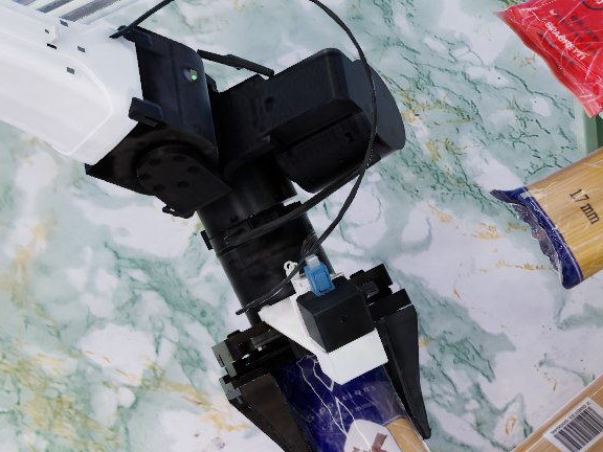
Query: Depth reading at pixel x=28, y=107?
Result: 1.52 metres
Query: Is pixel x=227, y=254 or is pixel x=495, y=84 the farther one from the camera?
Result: pixel x=495, y=84
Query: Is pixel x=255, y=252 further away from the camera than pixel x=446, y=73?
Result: no
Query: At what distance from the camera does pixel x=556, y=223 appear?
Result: 1.63 metres
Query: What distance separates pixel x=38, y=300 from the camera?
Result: 1.84 metres
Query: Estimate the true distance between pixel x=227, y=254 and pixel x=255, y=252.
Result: 0.02 metres
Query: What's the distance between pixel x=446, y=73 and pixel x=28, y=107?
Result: 0.46 metres
